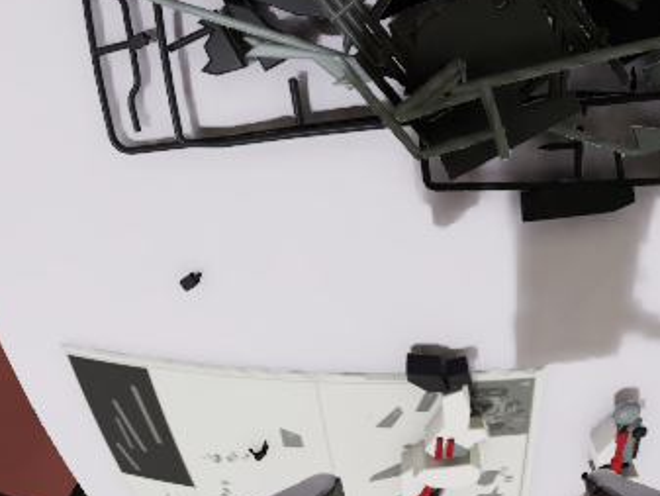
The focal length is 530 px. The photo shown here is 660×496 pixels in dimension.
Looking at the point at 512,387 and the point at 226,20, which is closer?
the point at 226,20

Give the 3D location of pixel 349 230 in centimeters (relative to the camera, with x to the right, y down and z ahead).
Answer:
(0.7, -0.6, 18.0)

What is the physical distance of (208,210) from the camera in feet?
0.609

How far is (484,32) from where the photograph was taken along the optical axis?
11.3 centimetres

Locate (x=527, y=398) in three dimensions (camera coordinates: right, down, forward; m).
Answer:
(0.076, 0.064, 0.200)

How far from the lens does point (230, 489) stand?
0.255m

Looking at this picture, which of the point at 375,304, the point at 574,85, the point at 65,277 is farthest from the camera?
the point at 65,277

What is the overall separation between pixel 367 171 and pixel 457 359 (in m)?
0.078

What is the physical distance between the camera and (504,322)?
188 mm

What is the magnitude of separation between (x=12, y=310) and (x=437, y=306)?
19.8 cm

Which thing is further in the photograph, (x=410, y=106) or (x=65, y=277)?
(x=65, y=277)

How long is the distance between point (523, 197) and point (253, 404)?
0.141m

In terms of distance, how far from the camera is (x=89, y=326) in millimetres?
223

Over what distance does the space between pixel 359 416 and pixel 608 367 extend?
0.103 meters

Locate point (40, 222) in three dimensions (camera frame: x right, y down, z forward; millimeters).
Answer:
(-122, -4, 204)

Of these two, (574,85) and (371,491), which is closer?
(574,85)

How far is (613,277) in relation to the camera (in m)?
0.173

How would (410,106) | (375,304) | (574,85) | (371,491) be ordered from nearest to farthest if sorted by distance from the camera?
(410,106), (574,85), (375,304), (371,491)

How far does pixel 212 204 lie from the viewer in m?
0.184

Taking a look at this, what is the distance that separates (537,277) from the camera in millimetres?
177

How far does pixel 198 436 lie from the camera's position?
23.8cm

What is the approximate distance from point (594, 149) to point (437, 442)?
122mm

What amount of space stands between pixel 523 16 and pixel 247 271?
129mm
